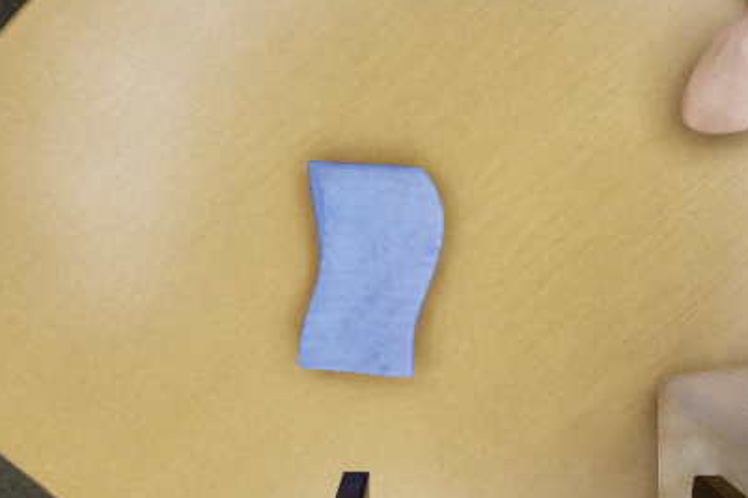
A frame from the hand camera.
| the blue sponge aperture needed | 6cm |
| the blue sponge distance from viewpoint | 30cm |
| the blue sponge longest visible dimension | 10cm |
